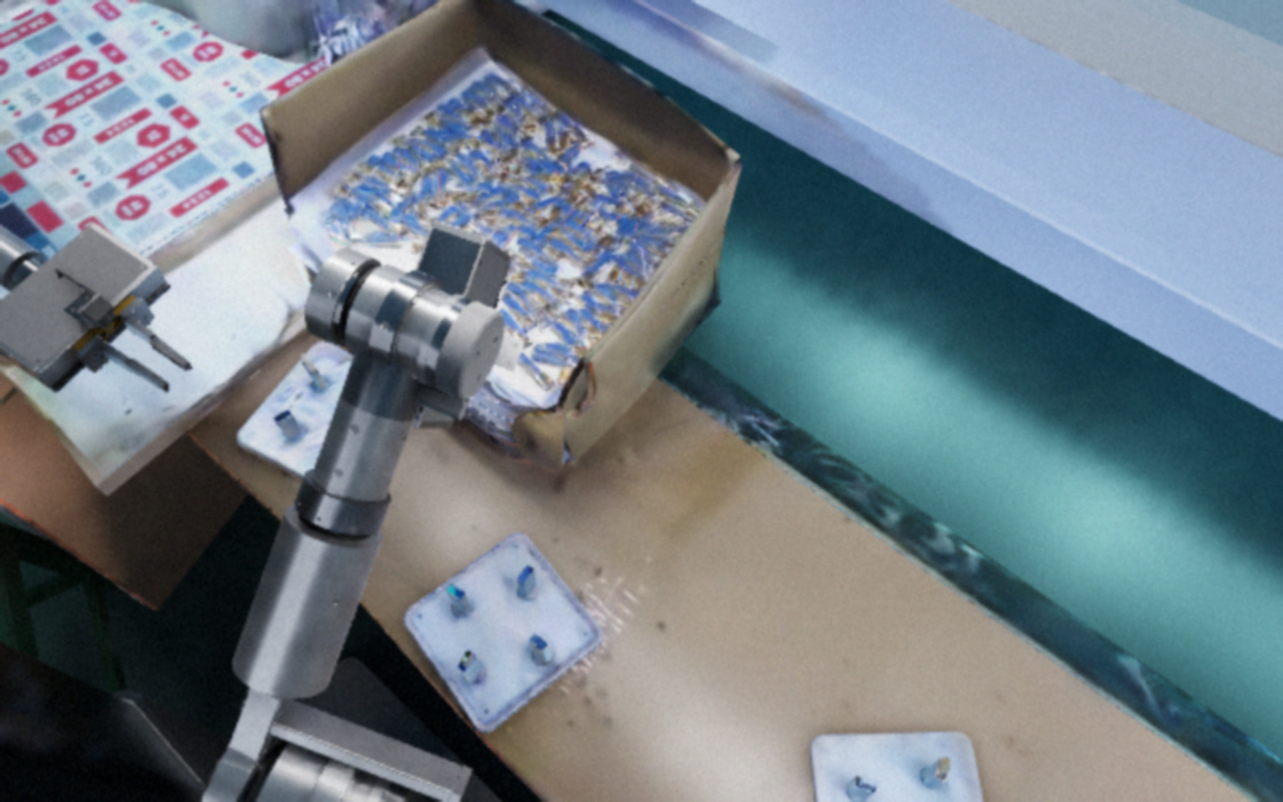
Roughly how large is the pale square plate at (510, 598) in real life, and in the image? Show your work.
Actual span ≈ 14.6 cm
Edge pixels: (441, 676), (565, 583)
Span in pixels = √((565 - 441)² + (676 - 583)²) = 155 px
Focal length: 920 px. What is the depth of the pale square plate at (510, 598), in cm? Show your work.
Distance from the camera = focal length · actual span / span in pixels = 920 · 14.6 / 155 = 86.7 cm
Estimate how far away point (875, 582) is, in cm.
92.6
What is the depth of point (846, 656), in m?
0.888
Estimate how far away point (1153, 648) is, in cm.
90.5
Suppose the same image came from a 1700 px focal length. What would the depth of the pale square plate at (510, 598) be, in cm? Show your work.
Distance from the camera = focal length · actual span / span in pixels = 1700 · 14.6 / 155 = 160.1 cm
